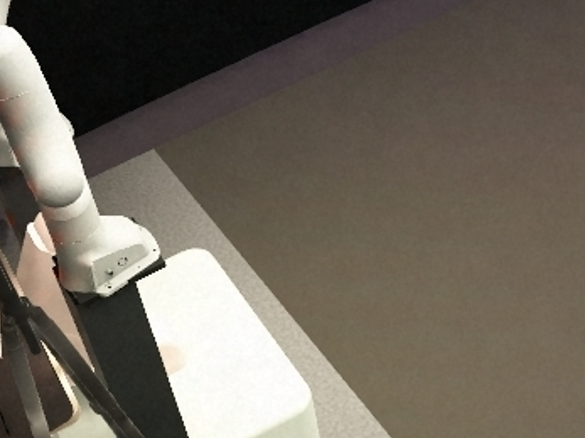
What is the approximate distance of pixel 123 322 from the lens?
8.593 ft

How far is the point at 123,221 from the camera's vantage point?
2.557 metres

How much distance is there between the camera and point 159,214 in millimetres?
4147

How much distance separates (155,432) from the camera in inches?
114.09

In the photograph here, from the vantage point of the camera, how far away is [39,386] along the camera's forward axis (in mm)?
2369

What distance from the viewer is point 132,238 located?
2.525 metres

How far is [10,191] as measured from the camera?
113.75 inches

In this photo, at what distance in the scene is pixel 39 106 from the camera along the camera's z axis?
2.206 meters
